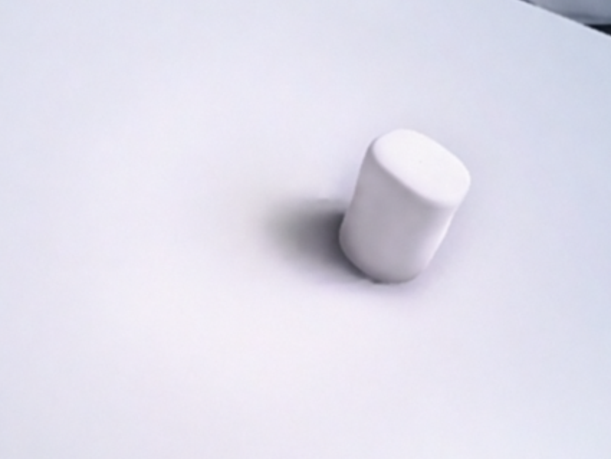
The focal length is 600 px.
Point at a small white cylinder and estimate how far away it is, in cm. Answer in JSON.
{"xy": [413, 190], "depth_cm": 10.6}
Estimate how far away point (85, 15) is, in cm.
16.1
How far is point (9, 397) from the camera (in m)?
0.088
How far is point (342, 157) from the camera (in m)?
0.145
